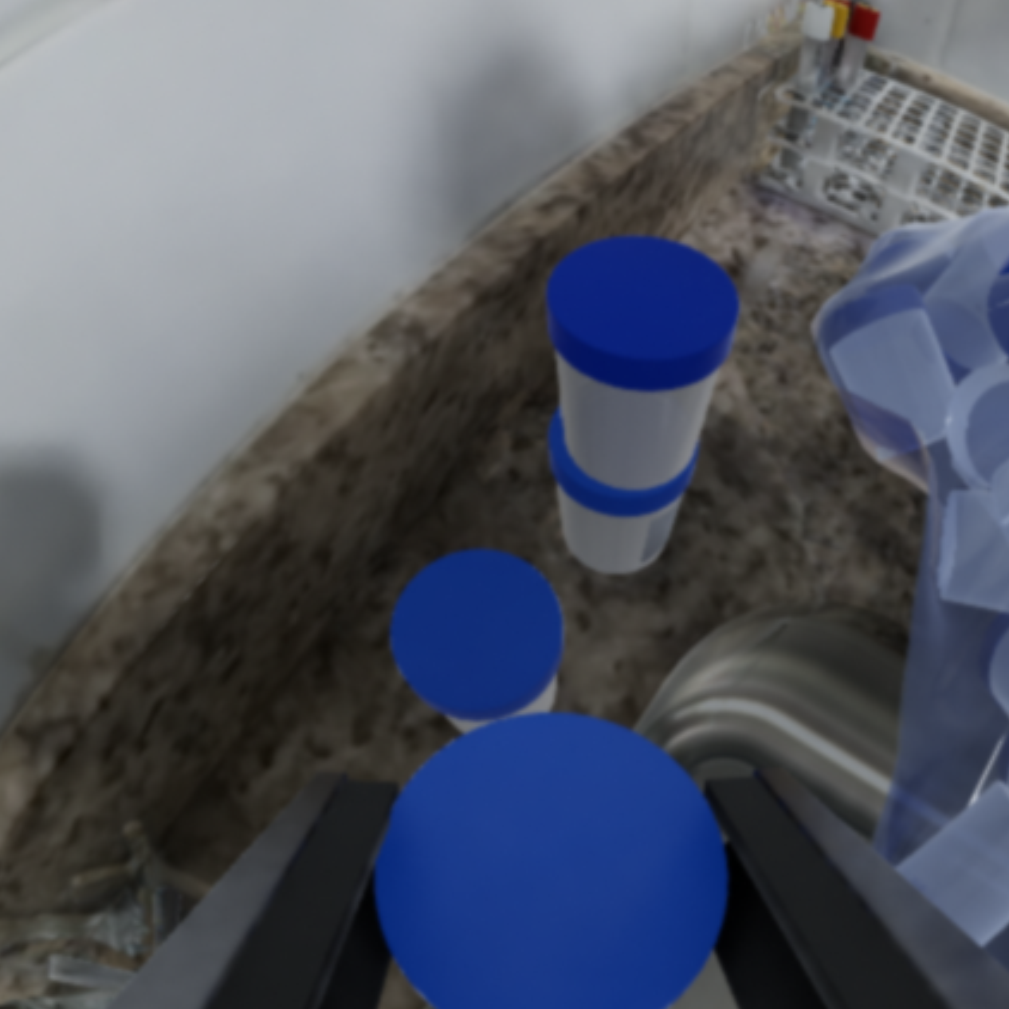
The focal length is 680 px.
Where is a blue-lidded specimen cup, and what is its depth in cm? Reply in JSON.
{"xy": [620, 445], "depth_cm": 16.9}
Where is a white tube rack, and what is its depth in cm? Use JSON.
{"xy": [826, 168], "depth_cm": 31.0}
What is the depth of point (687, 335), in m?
0.138
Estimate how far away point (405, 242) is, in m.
0.196
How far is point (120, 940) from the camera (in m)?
0.189
